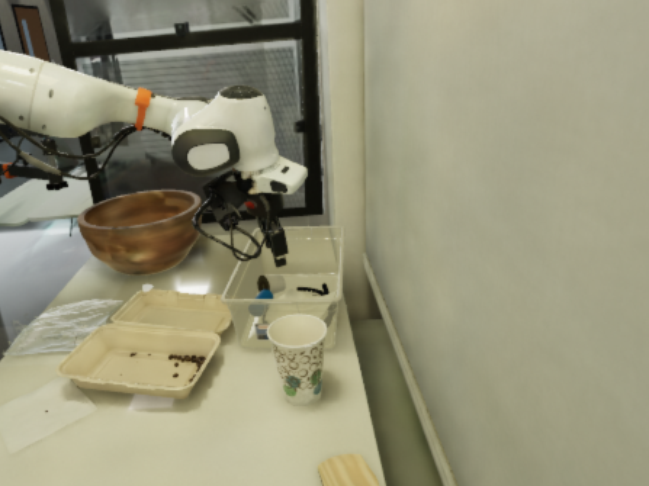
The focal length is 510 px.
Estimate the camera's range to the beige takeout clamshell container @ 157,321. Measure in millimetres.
around 995 mm

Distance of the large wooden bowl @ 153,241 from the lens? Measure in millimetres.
around 1148 mm

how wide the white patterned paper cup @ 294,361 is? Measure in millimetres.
around 71 mm

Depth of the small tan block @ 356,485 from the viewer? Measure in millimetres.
around 609 mm

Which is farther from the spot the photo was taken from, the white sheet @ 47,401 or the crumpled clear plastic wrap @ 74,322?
the crumpled clear plastic wrap

